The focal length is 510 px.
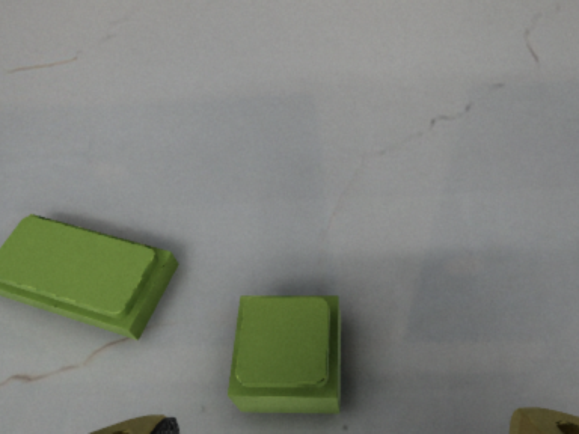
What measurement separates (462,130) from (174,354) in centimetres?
14.8

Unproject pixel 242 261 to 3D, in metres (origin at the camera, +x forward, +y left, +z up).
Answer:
(0.197, 0.018, -0.017)

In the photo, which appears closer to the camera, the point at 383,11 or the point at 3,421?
the point at 3,421

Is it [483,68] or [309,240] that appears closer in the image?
[309,240]

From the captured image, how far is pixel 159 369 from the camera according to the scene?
0.178m

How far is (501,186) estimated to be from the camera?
201mm

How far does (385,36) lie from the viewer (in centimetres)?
26.0

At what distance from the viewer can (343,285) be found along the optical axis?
18.6 cm

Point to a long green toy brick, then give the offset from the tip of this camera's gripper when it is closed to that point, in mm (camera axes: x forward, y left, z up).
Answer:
(98, 281), offset (92, 75, 16)

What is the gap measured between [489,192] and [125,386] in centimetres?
15.2

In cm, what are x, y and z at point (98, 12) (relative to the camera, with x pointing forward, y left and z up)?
(30.1, 10.9, 11.7)

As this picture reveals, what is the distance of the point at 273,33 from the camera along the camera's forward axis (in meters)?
0.272

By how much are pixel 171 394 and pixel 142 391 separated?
1.0 cm

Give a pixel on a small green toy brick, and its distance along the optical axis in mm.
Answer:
(294, 360), 148 mm

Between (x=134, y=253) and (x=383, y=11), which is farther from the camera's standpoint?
(x=383, y=11)

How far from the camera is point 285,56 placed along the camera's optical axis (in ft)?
0.856

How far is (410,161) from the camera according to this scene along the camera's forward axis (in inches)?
8.41

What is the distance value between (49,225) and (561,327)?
7.37 inches

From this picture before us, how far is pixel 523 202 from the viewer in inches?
7.71
